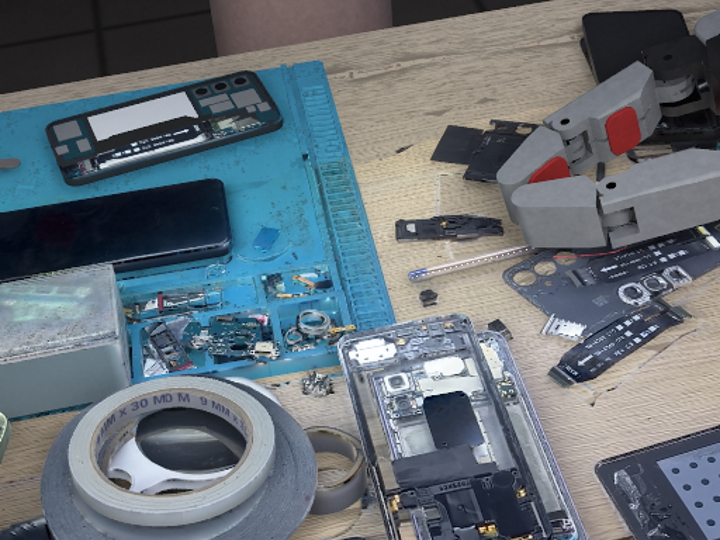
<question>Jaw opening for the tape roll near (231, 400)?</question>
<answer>10.4 centimetres</answer>
